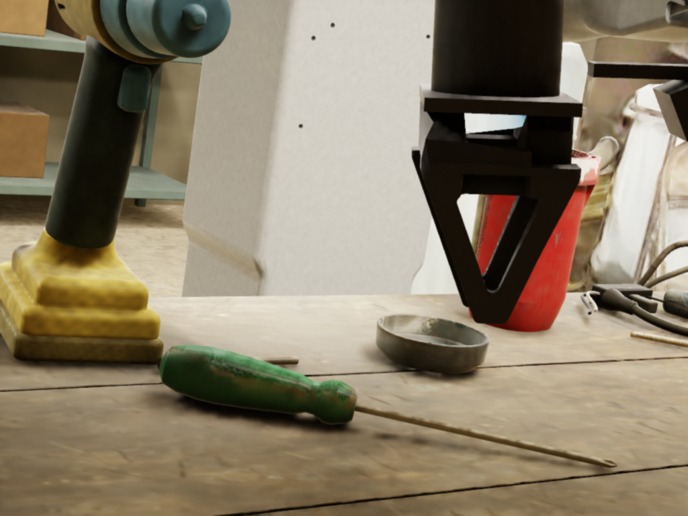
The nearer to the camera, of the grey ring near (422,343) and the green handled screwdriver near (195,369), is the green handled screwdriver.
Of the pair pixel (408,110) and pixel (478,166), the one farther out is pixel (408,110).
Relative to the camera, pixel (510,197) sits at a depth of 35.1 in.
The camera sees pixel (600,444) at a depth of 28.0 in.
The depth of pixel (109,384) is 27.1 in.
The segment joining the green handled screwdriver near (195,369) and pixel (478,166) has a length of 6.4 in.
The camera is separated from pixel (490,94) by 24.6 in.
In this image, the depth of pixel (581,107) is roughly 23.7 in.
